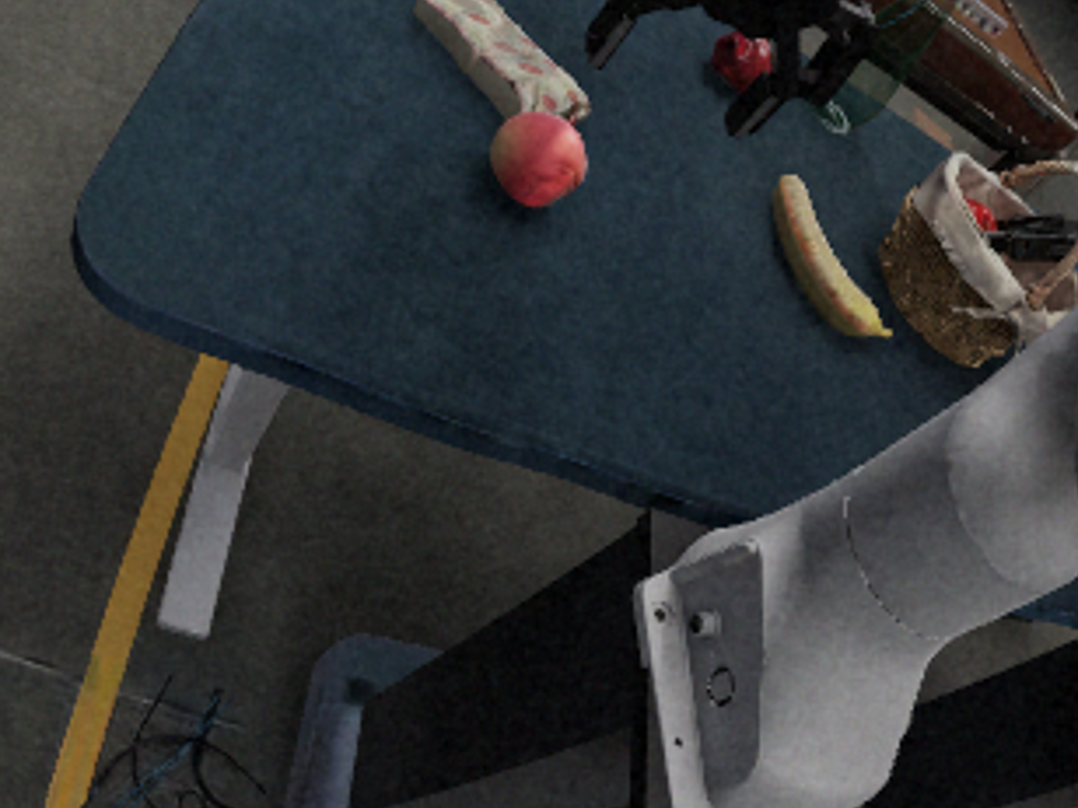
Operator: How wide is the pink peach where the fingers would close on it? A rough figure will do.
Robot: approximately 7 cm
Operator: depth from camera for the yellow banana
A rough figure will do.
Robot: approximately 82 cm
